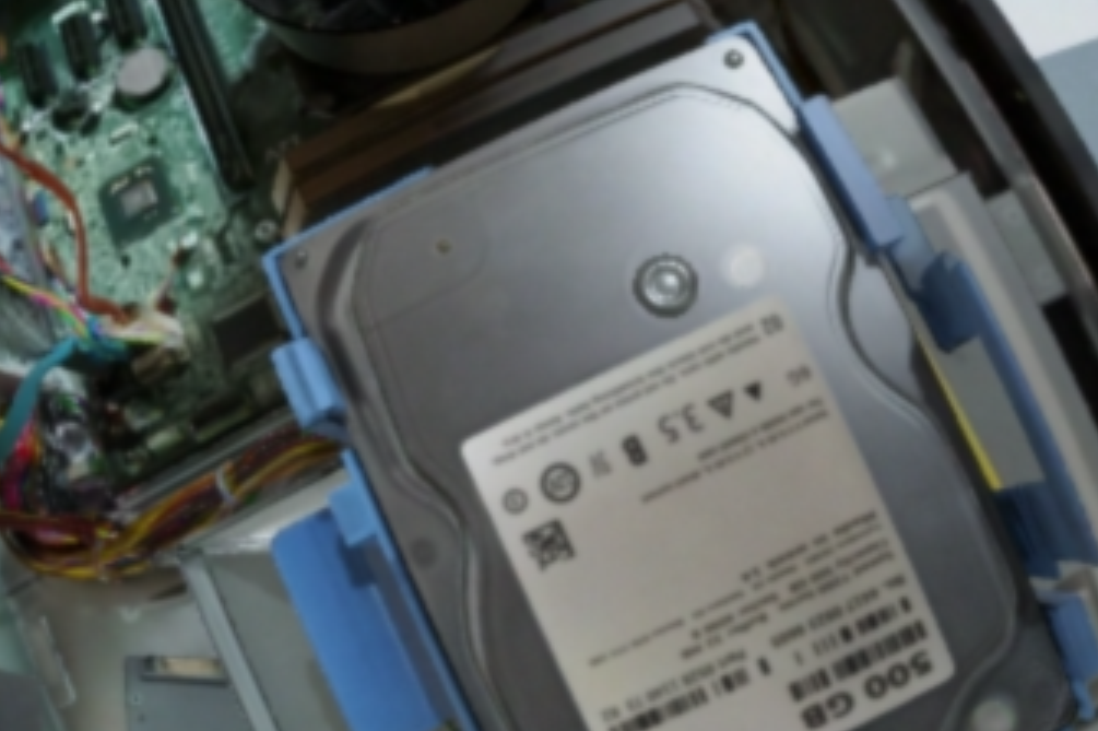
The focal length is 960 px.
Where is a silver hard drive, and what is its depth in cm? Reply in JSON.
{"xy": [788, 506], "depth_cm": 16.3}
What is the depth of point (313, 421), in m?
0.168
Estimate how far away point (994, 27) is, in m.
0.187
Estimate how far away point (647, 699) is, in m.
0.164
